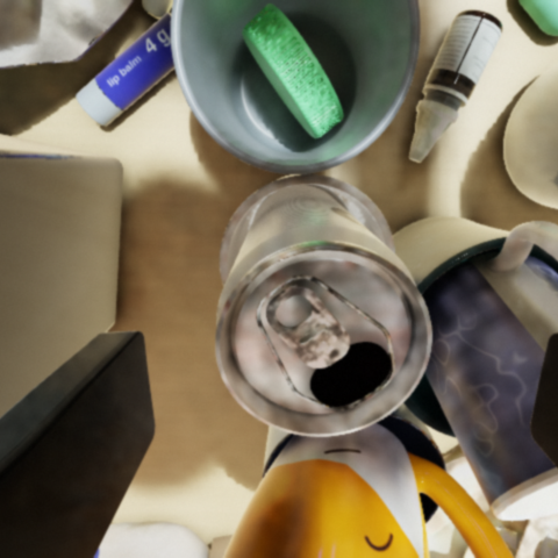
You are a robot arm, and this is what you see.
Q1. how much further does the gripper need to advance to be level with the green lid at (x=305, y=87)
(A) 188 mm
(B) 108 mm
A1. B

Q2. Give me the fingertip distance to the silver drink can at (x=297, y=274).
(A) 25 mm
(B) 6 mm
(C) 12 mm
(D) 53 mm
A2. A

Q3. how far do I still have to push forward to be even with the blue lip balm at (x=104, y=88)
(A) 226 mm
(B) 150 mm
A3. B

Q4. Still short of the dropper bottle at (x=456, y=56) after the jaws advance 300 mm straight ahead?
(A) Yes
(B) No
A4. B

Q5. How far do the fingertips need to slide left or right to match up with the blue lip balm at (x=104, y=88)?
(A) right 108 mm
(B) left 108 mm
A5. B

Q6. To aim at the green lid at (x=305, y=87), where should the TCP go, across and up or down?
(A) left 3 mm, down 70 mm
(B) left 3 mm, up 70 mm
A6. B

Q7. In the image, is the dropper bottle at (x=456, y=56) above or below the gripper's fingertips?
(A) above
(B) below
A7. A

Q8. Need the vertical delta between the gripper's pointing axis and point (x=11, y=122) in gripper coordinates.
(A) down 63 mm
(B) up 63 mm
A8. B

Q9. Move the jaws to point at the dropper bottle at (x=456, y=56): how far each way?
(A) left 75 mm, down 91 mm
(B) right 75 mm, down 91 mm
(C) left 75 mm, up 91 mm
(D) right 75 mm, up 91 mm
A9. D

